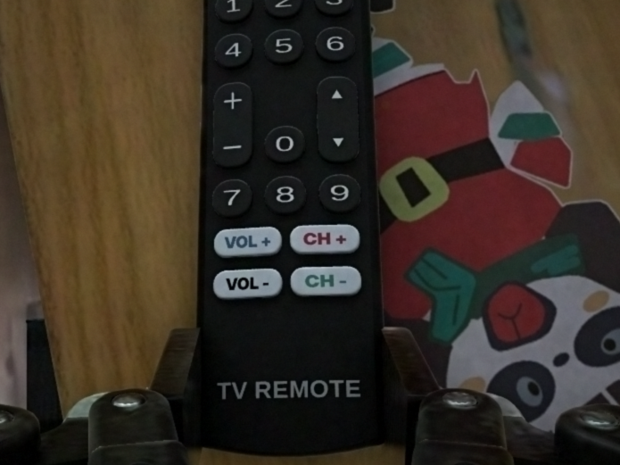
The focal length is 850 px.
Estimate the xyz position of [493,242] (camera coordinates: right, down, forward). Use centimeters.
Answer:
(4.5, 0.2, 20.9)

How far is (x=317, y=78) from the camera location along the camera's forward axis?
7.07 inches

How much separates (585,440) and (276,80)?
0.323ft

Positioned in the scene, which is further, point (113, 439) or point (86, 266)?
point (86, 266)

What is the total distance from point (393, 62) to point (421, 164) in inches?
1.11

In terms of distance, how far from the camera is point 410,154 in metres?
0.21

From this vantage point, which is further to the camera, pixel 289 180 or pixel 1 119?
pixel 1 119

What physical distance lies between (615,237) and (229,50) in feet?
0.34

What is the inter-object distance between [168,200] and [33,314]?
101.0 centimetres

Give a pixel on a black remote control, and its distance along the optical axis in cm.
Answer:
(309, 152), 17.5 cm

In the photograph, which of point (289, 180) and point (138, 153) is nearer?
point (289, 180)

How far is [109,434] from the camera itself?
11.2cm

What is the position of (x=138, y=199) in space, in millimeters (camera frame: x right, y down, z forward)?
(-42, -8, 208)

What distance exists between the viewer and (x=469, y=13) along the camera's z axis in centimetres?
22.3

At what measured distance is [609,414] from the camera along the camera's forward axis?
12.2 cm

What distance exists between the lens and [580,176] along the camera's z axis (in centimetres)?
21.4

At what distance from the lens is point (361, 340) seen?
163 millimetres

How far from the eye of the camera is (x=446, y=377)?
20.1 centimetres
